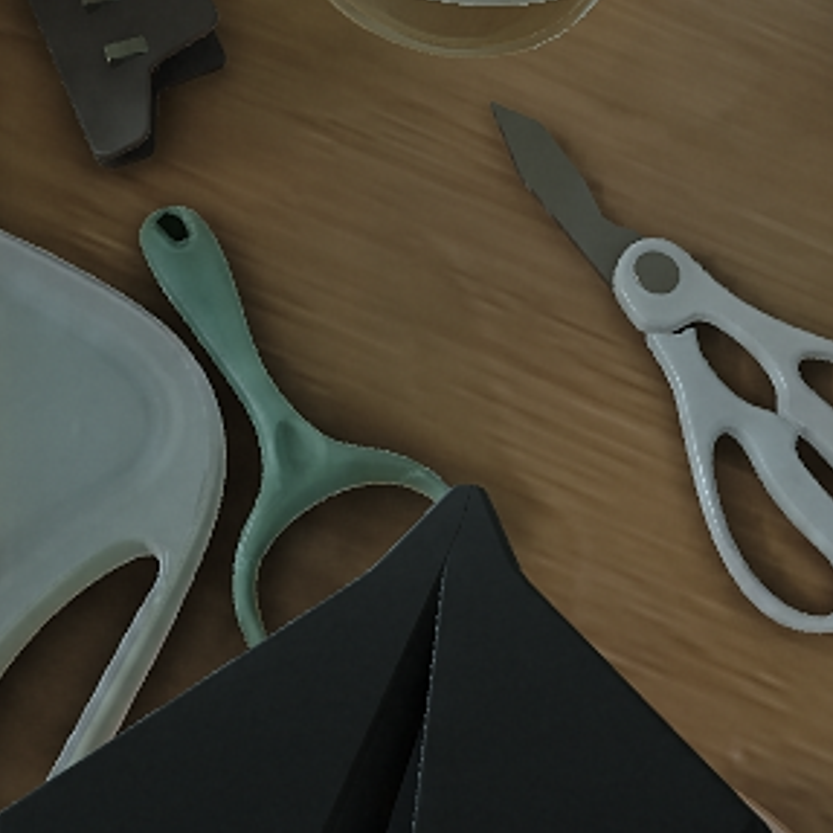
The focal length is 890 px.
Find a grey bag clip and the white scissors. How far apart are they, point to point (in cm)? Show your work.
Grey bag clip: pixel (91, 30), depth ~ 27.0 cm
White scissors: pixel (631, 259), depth ~ 27.4 cm
Gap in the image plane ~ 17.8 cm
Depth gap = 27.4 - 27.0 = 0.4 cm
Total distance = sqrt(gap in the image plane**2 + depth gap**2) = sqrt(17.8**2 + 0.4**2) = 17.8 cm
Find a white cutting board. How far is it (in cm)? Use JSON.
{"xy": [50, 512], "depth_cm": 20.7}
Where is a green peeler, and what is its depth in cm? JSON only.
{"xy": [201, 262], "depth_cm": 24.6}
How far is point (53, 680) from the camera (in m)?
0.208
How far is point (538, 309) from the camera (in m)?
0.271
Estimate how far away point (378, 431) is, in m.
0.246
